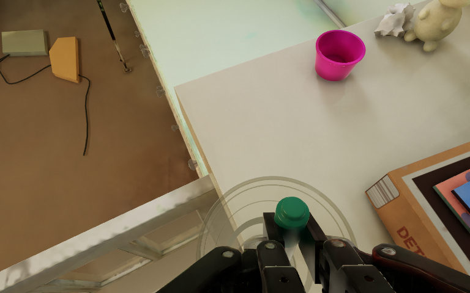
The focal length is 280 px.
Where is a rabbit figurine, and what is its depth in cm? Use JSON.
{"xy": [426, 27], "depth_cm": 34.6}
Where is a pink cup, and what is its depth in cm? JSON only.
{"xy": [330, 65], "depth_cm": 31.6}
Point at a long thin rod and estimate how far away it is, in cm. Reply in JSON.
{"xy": [117, 47], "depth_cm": 163.0}
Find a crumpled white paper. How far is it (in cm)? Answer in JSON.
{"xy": [390, 22], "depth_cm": 35.2}
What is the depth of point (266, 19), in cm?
71.0
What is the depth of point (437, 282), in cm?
9.7
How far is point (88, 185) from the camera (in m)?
1.449
